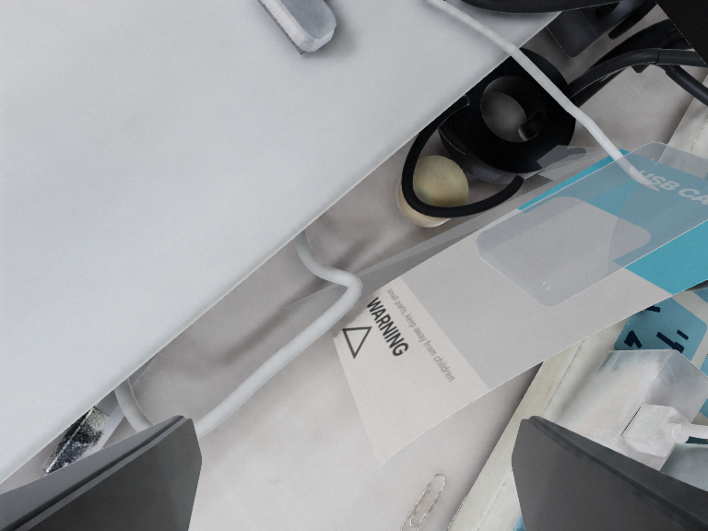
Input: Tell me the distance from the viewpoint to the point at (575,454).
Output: 7.6 cm from the camera.
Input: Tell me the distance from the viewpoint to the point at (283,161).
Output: 23.4 cm from the camera.
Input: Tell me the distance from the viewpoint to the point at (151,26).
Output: 23.2 cm from the camera.
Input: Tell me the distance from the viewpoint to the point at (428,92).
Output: 24.9 cm from the camera.
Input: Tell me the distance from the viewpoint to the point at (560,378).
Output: 27.5 cm from the camera.
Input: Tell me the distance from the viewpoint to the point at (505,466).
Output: 26.9 cm from the camera.
